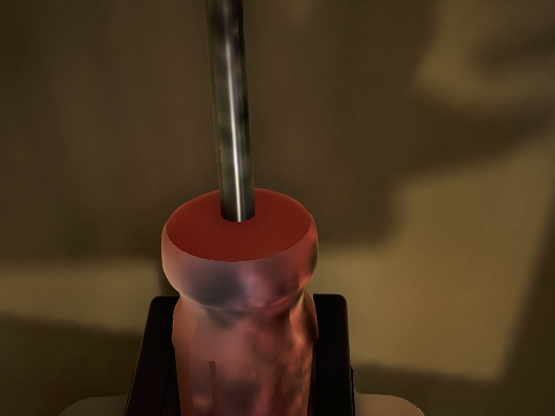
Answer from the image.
depth from camera for the red screwdriver @ column 240, row 254
Use inches. Format: JSON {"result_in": 5.1}
What's the camera depth reading for the point at column 376, row 251, in inches? Format: JSON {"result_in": 7.3}
From where the camera stands, is the point at column 96, row 3 or the point at column 87, row 369 closer? Format: JSON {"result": "point at column 96, row 3"}
the point at column 238, row 265 or the point at column 376, row 237 nearer to camera
Format: JSON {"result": "point at column 238, row 265"}
How far is the point at column 105, row 358 from me, looking through this camera, in inches? Format: JSON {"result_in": 7.7}
20 inches — is the point at column 8, row 258 closer than that to the camera? Format: JSON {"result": true}
Tell me the distance between the point at column 238, row 265 and the point at column 376, row 251. Use inches. Format: JSON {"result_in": 2.5}
